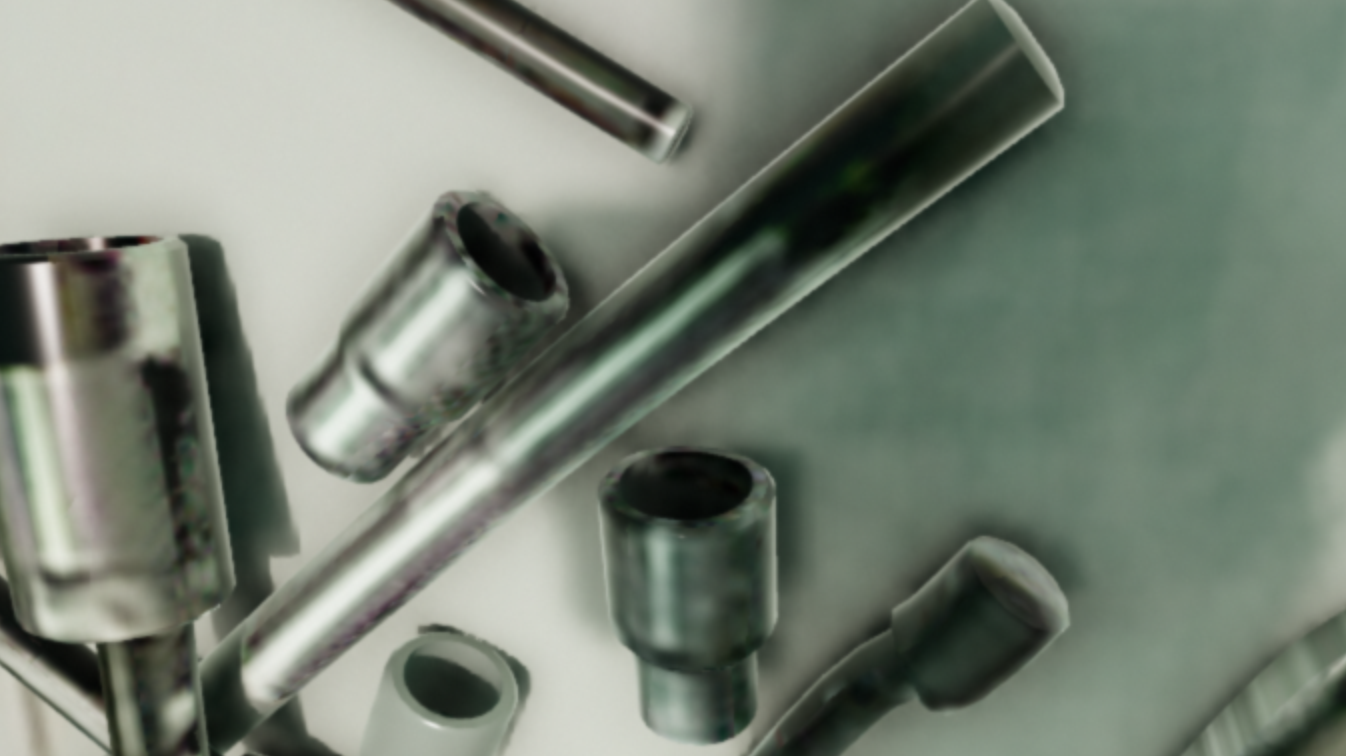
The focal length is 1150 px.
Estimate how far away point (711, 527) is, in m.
0.148
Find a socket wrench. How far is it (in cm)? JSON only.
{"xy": [995, 593], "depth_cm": 15.1}
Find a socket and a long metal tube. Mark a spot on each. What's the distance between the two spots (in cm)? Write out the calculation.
Socket: pixel (719, 587), depth: about 15.1 cm
Long metal tube: pixel (763, 251), depth: about 13.5 cm
Offset in the image plane: about 4.1 cm
Depth offset = 15.1 - 13.5 = 1.6 cm
Straight-line distance = sqrt(offset in the image plane^2 + depth offset^2) = sqrt(4.1^2 + 1.6^2) = 4.4 cm
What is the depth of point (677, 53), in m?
0.143
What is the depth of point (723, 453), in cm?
16.5
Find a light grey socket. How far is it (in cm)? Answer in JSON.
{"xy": [415, 743], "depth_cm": 17.9}
